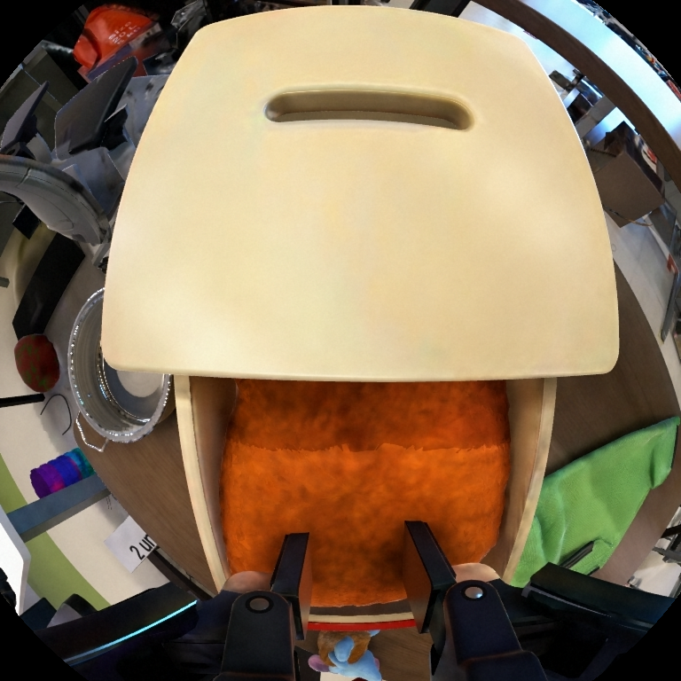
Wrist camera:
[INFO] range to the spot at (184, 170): 6 centimeters.
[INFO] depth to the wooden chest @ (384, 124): 6 centimeters.
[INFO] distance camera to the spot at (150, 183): 6 centimeters.
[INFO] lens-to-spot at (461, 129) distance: 7 centimeters.
